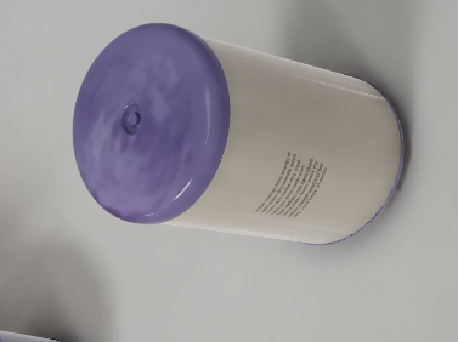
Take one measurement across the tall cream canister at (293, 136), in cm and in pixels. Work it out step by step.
Actual size ~ 6.2 cm
Endpoints: (273, 238), (308, 64)
Apparent size = sqrt((308 - 273)**2 + (238 - 64)**2) = 177 px
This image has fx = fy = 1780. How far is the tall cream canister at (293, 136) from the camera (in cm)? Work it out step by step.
Distance from the camera = focal length * actual size / apparent size = 1780 * 6.2 / 177 = 62.4 cm
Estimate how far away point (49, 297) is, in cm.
76.3
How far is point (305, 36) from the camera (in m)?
0.683
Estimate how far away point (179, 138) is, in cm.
56.5
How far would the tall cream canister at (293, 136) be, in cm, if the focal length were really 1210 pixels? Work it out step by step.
Distance from the camera = focal length * actual size / apparent size = 1210 * 6.2 / 177 = 42.4 cm
